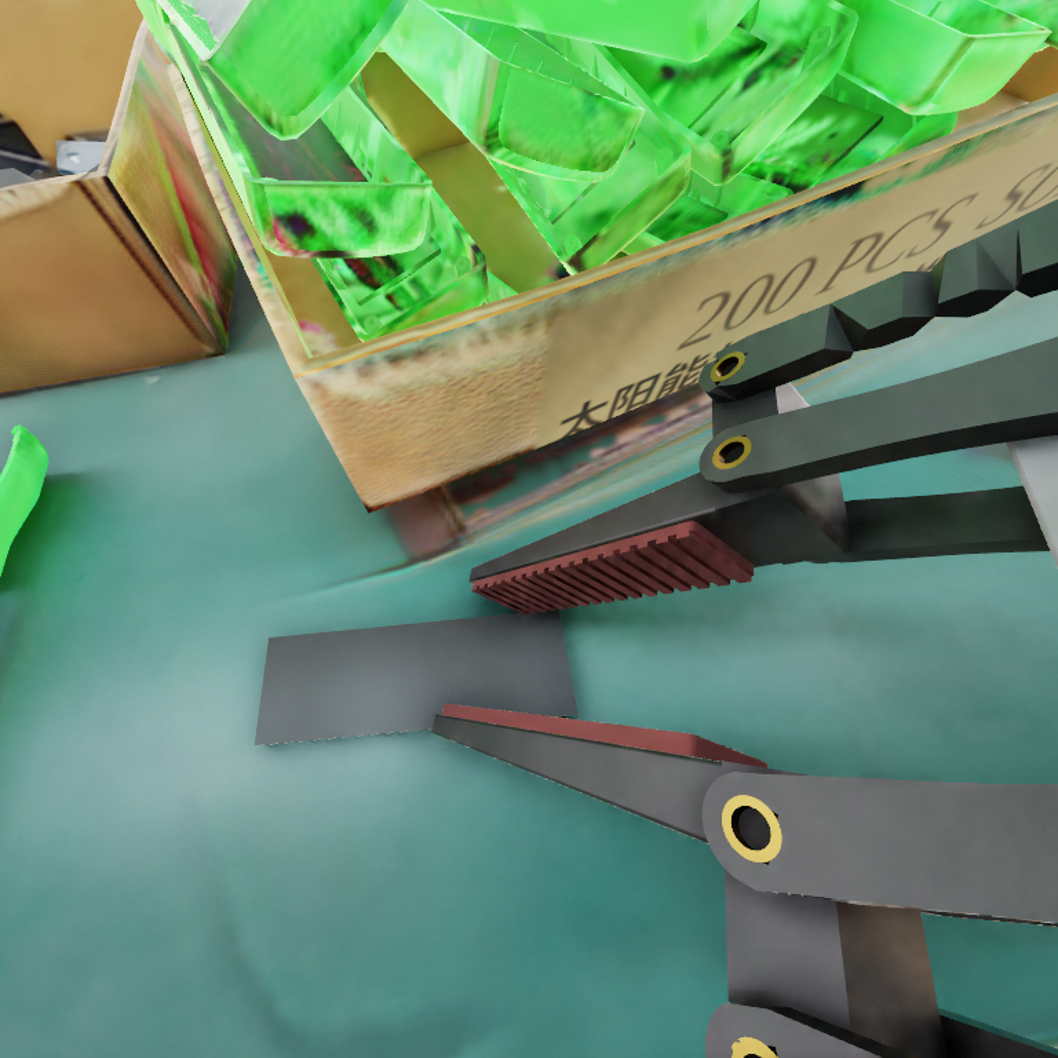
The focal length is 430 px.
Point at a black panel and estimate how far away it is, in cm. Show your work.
Pixel: (334, 703)
Edge pixels: (261, 691), (568, 662)
Apparent span = sqrt((568 - 261)^2 + (691 - 662)^2) = 308 px
True span: about 9.3 cm
Distance from the camera = focal length * true span / apparent span = 430 * 9.3 / 308 = 13.0 cm
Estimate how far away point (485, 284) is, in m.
0.124
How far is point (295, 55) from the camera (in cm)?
6.9
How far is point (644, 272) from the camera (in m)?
0.102
